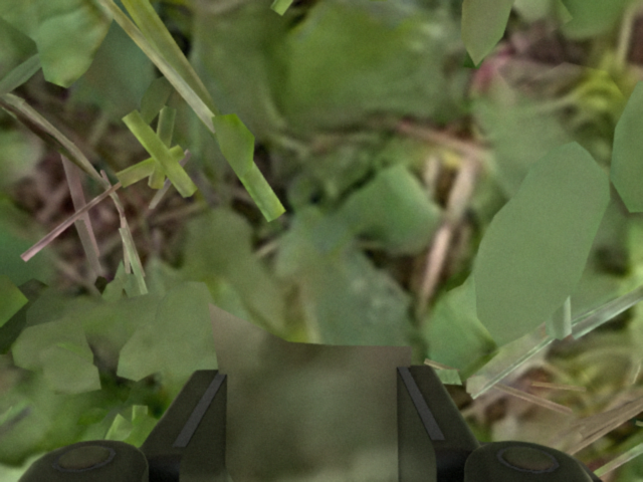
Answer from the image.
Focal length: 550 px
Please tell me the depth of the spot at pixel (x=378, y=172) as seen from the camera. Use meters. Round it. 0.24 meters.
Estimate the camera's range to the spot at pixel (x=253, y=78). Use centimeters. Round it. 25 centimeters.
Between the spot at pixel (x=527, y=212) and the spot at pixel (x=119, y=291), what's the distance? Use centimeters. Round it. 17 centimeters.
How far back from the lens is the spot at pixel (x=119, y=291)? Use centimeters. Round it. 24 centimeters.
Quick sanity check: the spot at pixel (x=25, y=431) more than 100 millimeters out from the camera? Yes.
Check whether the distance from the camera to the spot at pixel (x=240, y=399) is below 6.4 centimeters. No.
